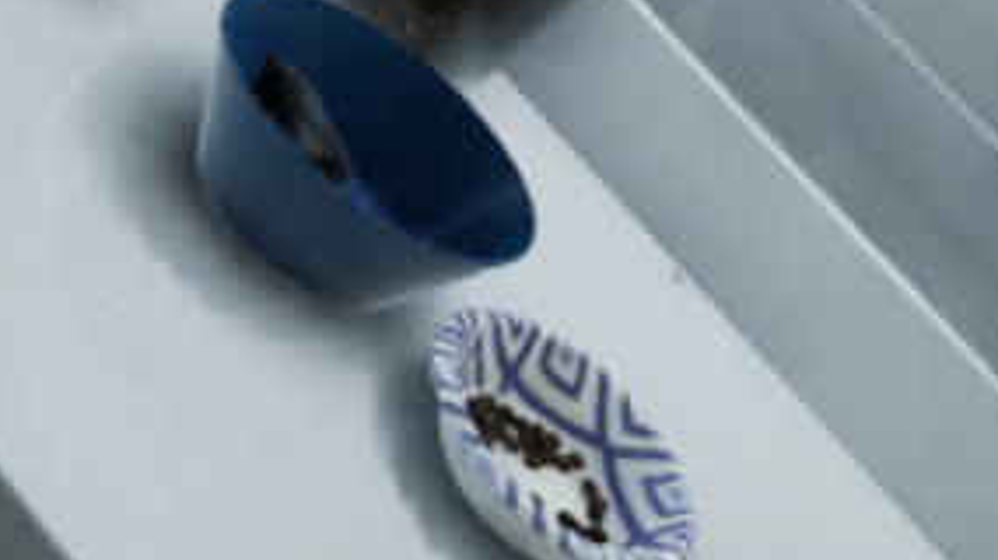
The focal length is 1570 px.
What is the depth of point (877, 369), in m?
0.986
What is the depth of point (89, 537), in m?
0.500
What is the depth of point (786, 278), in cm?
100.3
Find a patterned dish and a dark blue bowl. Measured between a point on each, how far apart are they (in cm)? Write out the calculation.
Patterned dish: at (516, 365), depth ≈ 73.4 cm
Dark blue bowl: at (414, 187), depth ≈ 78.7 cm
Offset in the image plane ≈ 9.9 cm
Depth offset = 78.7 − 73.4 = 5.3 cm
Total distance = √(offset in the image plane² + depth offset²) = √(9.9² + 5.3²) = 11.2 cm
